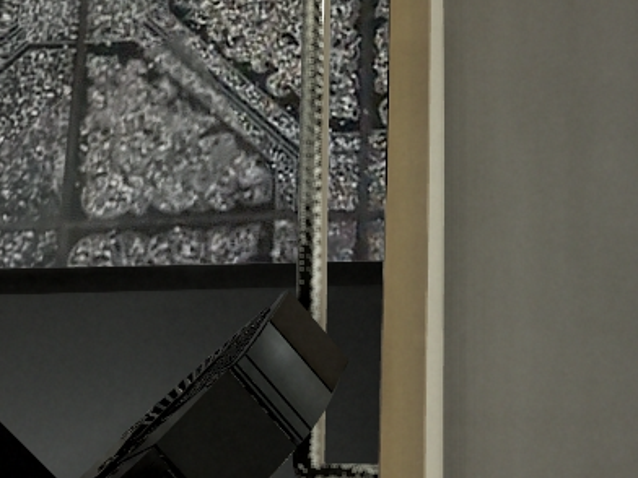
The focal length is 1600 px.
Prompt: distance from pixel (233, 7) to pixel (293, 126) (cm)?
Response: 16.4

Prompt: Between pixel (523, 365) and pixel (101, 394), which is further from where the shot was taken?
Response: pixel (101, 394)

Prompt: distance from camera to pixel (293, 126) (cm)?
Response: 165.8

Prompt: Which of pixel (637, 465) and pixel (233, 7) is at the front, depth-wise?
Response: pixel (637, 465)

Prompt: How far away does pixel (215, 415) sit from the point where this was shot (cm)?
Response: 38.8

